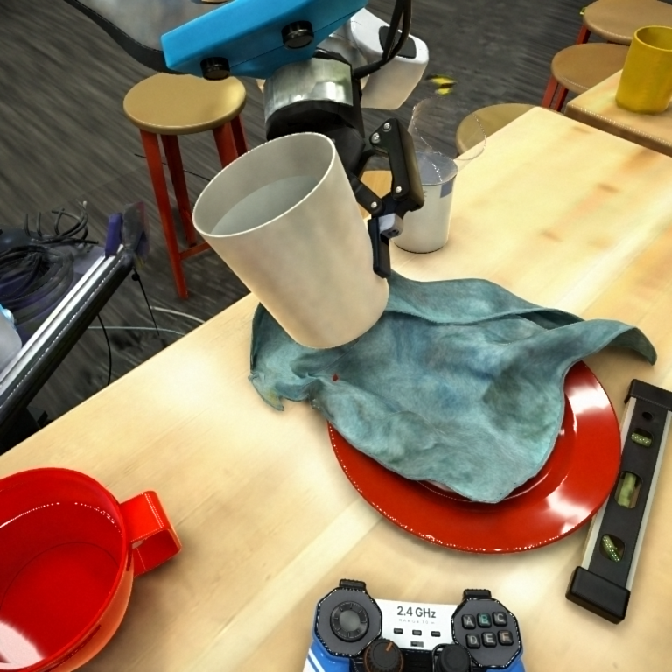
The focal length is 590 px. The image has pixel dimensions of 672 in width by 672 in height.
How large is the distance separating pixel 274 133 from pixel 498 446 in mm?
319

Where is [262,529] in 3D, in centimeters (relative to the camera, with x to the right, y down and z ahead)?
(-6.0, 15.9, 48.1)

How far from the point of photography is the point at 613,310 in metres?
0.641

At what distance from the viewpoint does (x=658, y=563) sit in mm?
459

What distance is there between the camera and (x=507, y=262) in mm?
695

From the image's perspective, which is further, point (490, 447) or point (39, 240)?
point (39, 240)

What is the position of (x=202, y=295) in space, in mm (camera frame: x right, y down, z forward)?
(-464, -141, 2034)

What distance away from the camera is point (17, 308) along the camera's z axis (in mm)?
904

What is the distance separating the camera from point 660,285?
0.665 meters

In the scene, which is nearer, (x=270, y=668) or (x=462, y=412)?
(x=270, y=668)

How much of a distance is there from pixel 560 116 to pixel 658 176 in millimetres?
190

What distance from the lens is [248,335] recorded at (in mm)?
623

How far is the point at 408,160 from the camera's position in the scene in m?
0.389

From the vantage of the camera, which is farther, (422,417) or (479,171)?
(479,171)

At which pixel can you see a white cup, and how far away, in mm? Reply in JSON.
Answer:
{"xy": [316, 269], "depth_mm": 351}

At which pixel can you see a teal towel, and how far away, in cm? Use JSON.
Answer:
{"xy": [486, 402], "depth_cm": 54.9}

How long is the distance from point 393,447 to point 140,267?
0.717 meters

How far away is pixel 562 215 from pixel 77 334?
72.6 centimetres

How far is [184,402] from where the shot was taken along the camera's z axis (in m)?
0.566
